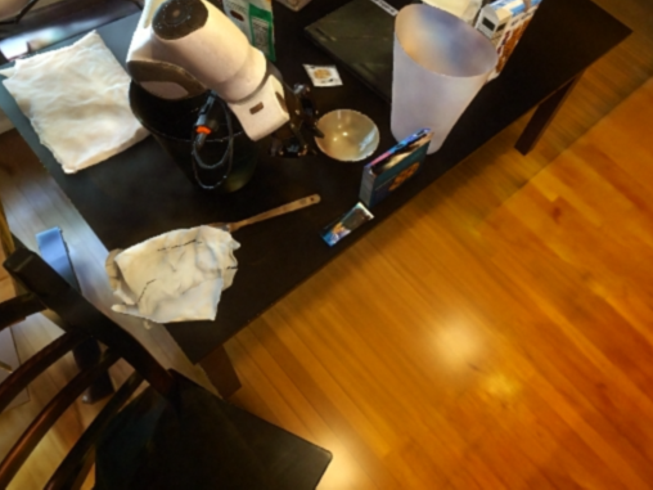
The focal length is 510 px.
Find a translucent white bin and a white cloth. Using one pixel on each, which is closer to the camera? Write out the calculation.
Translucent white bin: at (429, 77), depth: about 110.3 cm
White cloth: at (90, 91), depth: about 127.4 cm
Depths: 110.3 < 127.4
Closer to the camera: translucent white bin
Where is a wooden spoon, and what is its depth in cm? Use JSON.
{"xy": [287, 208], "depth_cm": 121.4}
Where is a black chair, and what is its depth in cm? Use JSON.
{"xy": [217, 452], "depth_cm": 121.4}
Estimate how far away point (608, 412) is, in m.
1.865
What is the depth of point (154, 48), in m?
0.642
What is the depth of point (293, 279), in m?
1.137
